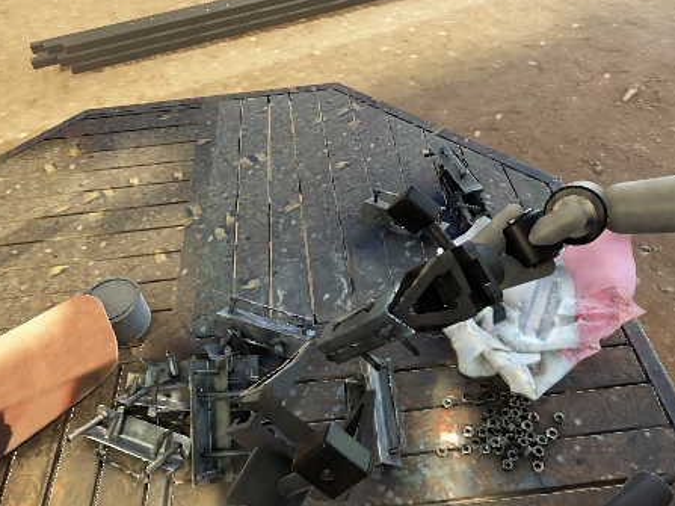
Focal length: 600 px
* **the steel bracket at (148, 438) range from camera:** 80.6cm
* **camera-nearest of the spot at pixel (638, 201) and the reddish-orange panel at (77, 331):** the spot at pixel (638, 201)
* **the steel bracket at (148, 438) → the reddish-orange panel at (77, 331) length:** 19.0cm
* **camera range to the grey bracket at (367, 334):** 57.9cm
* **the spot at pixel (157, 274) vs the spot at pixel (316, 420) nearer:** the spot at pixel (316, 420)
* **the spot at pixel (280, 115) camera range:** 129.9cm
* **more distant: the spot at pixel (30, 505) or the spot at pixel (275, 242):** the spot at pixel (275, 242)
